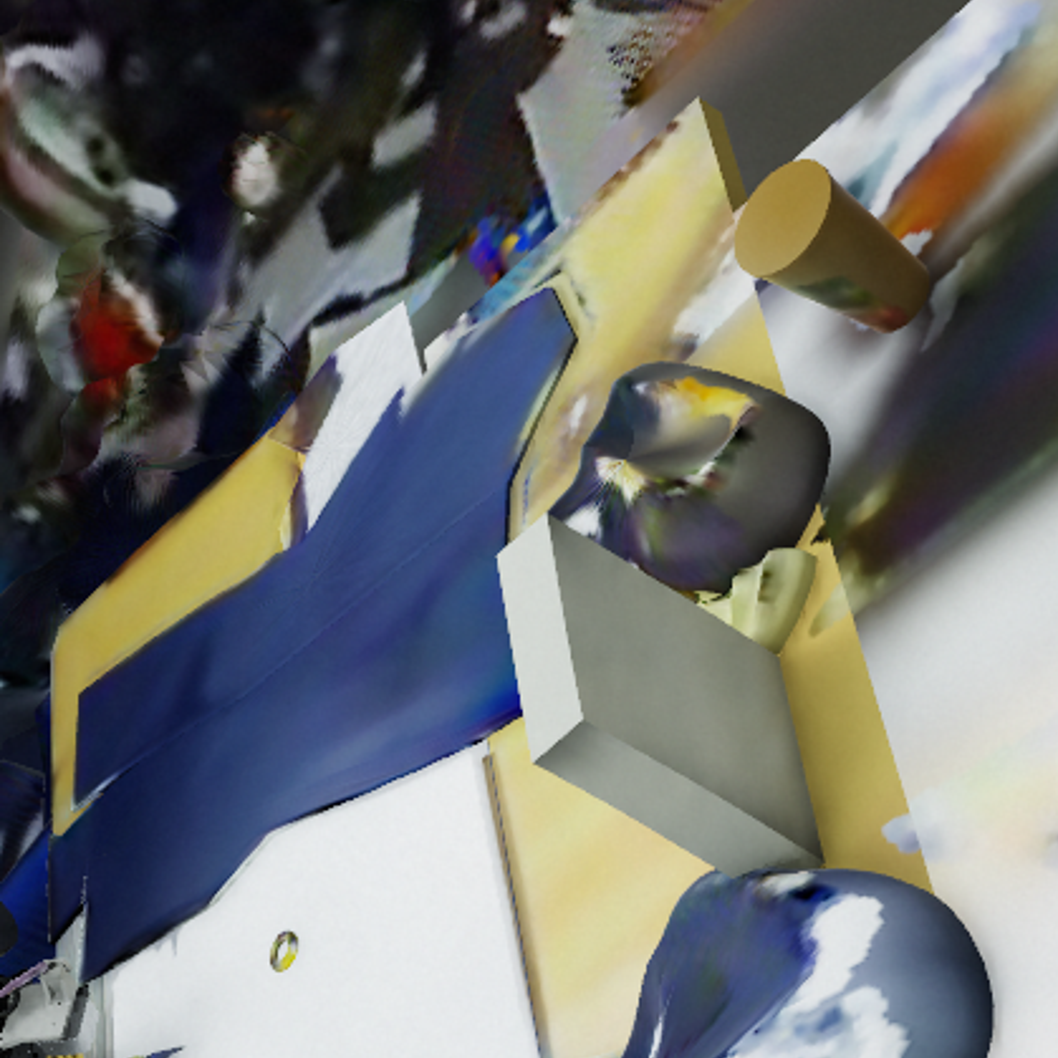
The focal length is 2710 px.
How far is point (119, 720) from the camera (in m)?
2.595
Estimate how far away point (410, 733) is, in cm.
223.6
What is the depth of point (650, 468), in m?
2.035
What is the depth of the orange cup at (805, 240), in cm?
201.5
